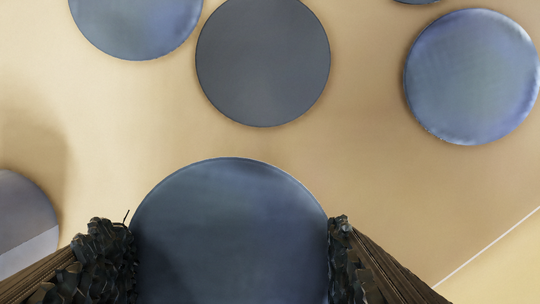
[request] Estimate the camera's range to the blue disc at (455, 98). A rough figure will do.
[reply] about 15 centimetres
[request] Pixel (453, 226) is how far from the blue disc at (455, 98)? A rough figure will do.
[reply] about 4 centimetres
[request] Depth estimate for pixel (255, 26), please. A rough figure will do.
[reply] about 15 centimetres
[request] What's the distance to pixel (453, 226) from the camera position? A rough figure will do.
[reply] about 15 centimetres
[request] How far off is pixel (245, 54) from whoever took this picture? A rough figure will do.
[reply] about 15 centimetres
